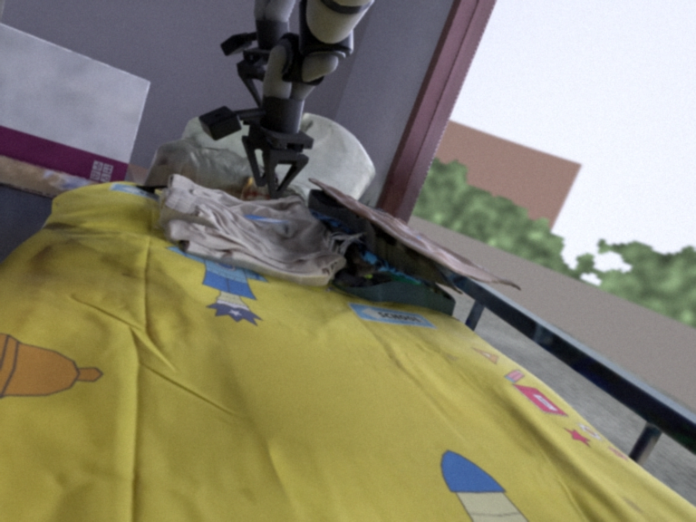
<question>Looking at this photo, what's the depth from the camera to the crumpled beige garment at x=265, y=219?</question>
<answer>Around 30.9 inches.</answer>
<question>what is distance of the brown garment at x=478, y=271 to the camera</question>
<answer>I'd say 29.0 inches.</answer>
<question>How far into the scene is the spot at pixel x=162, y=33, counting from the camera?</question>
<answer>I'd say 63.2 inches.</answer>
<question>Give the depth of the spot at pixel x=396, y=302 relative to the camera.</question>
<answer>The depth is 28.8 inches.</answer>
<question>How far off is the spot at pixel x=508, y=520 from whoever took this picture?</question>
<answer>I'd say 12.5 inches.</answer>
